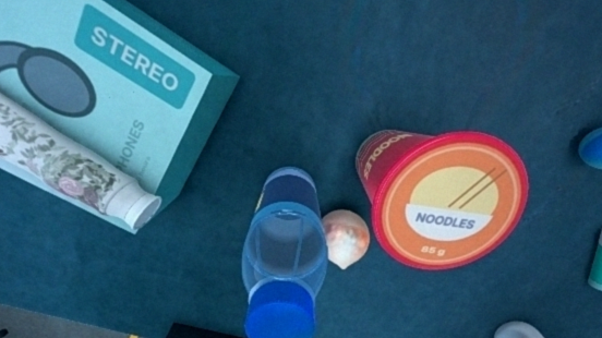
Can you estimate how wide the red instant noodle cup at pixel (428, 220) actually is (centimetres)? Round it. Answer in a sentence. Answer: The width across the red instant noodle cup at pixel (428, 220) works out to 11 cm.
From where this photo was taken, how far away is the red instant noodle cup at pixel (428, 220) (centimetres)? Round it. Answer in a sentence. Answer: The depth of the red instant noodle cup at pixel (428, 220) is 18 cm.
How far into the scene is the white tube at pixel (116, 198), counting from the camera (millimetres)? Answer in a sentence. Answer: The white tube at pixel (116, 198) sits 177 mm from the camera.
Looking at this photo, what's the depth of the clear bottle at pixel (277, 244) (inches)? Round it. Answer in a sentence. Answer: The distance between the lens and the clear bottle at pixel (277, 244) is 6 in.
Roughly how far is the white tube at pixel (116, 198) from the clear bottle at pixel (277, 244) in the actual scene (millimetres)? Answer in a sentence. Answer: Measured in 3D, the distance from the white tube at pixel (116, 198) to the clear bottle at pixel (277, 244) is 125 mm.
